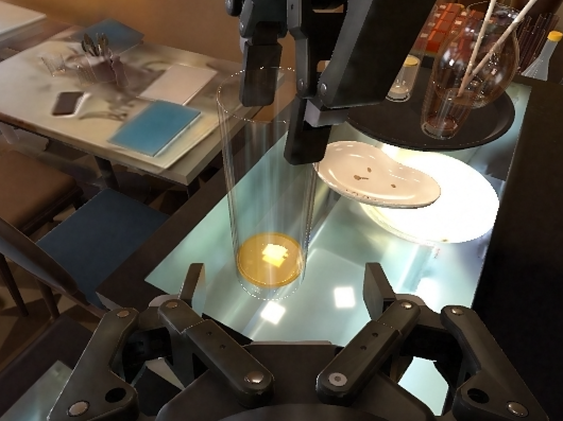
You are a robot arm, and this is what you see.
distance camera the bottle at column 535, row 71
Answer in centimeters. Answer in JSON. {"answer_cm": 111.8}
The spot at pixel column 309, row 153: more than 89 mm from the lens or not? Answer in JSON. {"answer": true}
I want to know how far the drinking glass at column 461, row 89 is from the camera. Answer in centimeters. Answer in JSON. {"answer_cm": 70.9}
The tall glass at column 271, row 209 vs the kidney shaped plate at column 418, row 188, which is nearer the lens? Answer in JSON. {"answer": "tall glass"}
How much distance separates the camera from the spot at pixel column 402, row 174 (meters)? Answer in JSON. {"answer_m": 0.624}
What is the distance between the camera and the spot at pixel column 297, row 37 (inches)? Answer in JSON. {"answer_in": 6.8}
